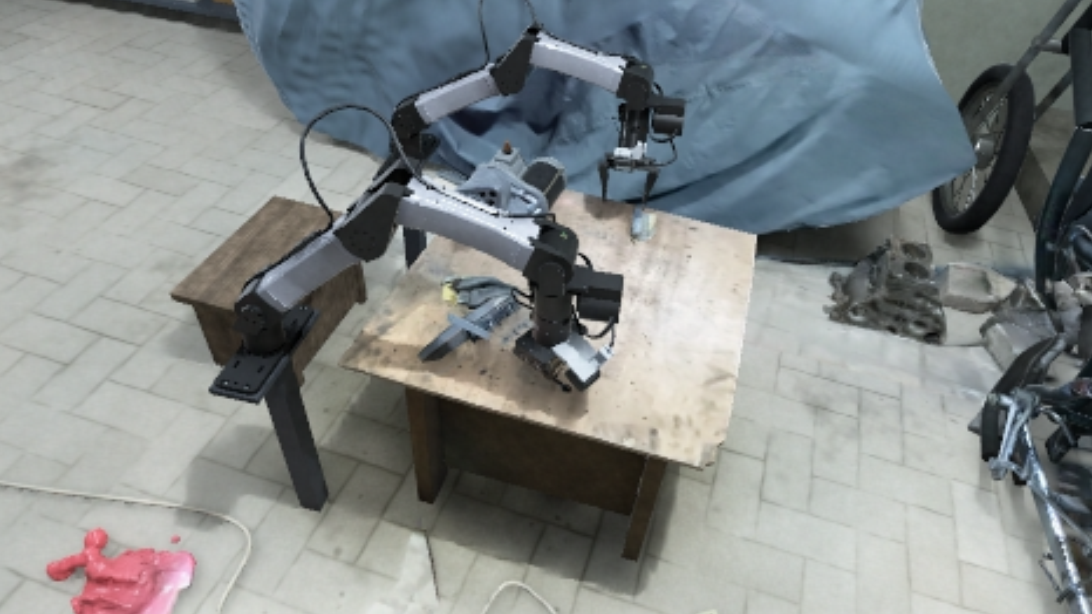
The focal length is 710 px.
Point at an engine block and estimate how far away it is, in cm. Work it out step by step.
Location: (905, 294)
Opposite edges: (834, 290), (939, 290)
Span in pixels = 939 - 834 = 105 px
True span ≈ 30.7 cm
Depth = focal length * true span / span in pixels = 710 * 30.7 / 105 = 207.6 cm
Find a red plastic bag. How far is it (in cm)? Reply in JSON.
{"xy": [108, 603], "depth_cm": 125.7}
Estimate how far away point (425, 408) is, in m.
1.304
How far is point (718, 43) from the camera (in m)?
1.807
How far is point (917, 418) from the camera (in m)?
1.843
